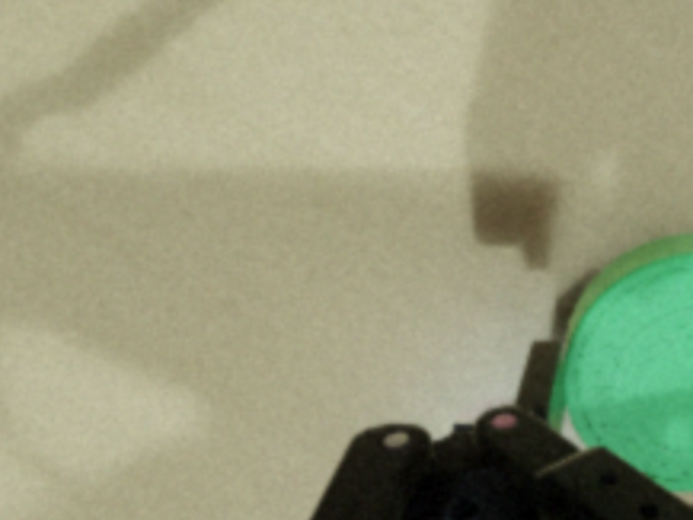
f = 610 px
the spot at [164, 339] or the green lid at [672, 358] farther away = The spot at [164, 339].
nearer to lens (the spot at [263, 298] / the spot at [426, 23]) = The spot at [426, 23].
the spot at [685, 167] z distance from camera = 0.139 m.
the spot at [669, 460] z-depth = 0.141 m.
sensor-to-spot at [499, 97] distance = 0.153 m.
